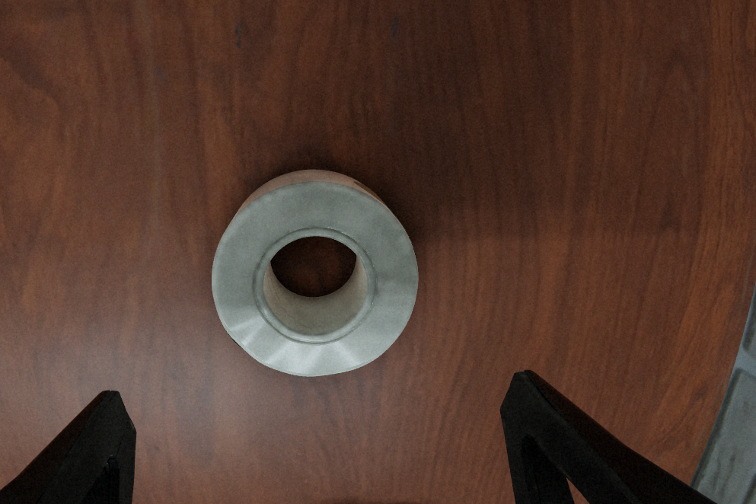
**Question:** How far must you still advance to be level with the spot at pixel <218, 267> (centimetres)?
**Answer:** 3.9 cm

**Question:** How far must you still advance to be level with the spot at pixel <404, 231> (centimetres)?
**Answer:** 4.2 cm

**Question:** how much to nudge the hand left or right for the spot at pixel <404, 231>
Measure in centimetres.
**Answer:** Right: 2.3 cm

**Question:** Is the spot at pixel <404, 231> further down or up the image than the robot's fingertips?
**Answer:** Up

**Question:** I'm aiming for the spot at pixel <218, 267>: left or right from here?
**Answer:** Left

